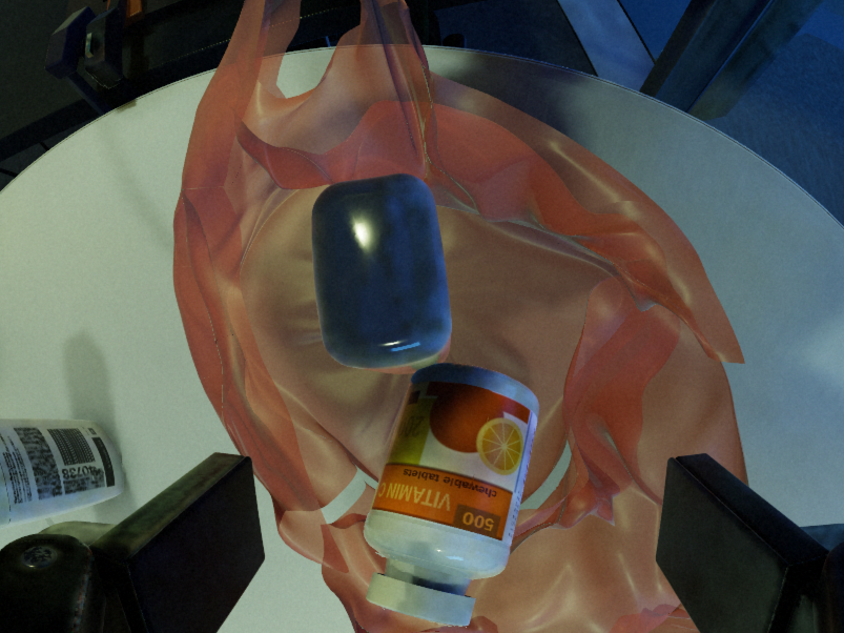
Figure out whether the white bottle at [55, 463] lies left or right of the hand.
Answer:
Left
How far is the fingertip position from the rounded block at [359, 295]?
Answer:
8 cm
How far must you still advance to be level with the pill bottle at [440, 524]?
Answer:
7 cm
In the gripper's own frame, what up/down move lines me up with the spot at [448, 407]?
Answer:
Down by 1 cm
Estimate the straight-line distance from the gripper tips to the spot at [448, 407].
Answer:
10 cm
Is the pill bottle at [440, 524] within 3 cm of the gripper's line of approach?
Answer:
No
